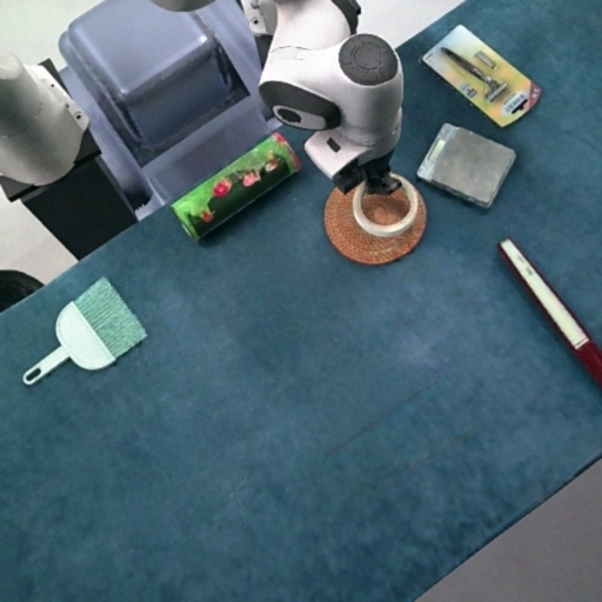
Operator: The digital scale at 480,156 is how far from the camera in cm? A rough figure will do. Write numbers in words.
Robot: one hundred thirty-eight centimetres
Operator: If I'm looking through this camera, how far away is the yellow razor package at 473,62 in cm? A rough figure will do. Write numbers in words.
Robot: one hundred forty-two centimetres
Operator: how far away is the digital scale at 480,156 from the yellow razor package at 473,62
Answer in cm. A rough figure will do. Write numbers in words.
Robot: seventeen centimetres
